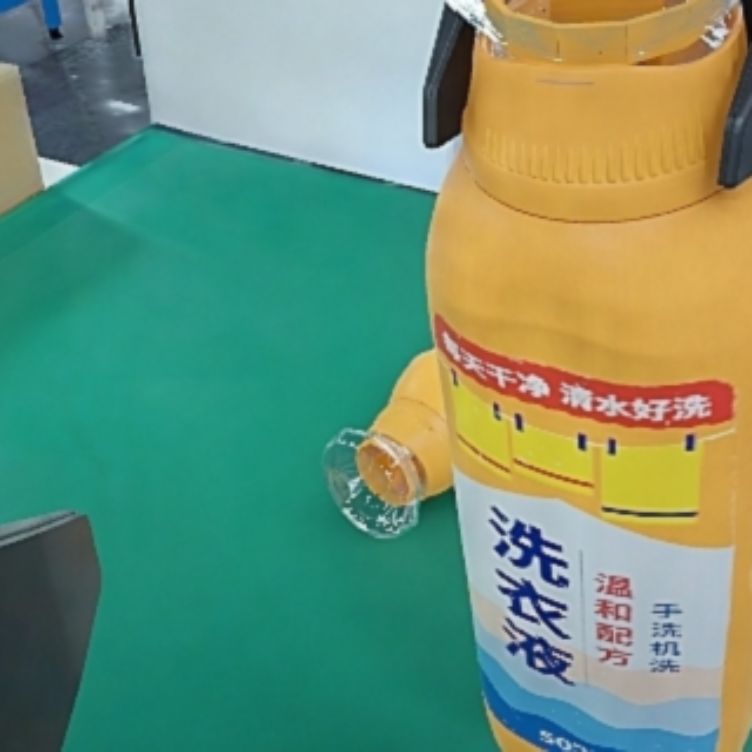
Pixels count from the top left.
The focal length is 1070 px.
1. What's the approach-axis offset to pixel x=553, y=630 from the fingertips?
9.3 cm
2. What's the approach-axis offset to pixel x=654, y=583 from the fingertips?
8.2 cm
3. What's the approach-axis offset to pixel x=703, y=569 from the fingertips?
8.1 cm
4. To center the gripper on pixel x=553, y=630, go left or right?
right
